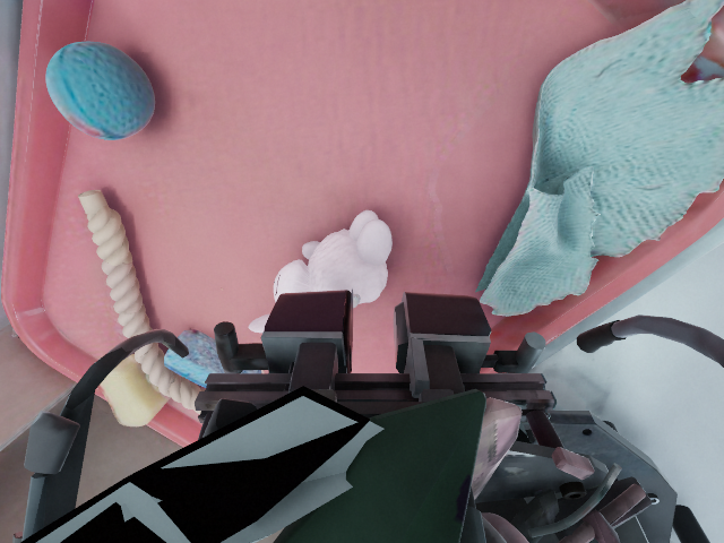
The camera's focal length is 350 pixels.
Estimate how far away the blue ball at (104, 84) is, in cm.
15.9
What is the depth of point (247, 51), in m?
0.163
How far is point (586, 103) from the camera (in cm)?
14.4
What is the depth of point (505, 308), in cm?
18.6
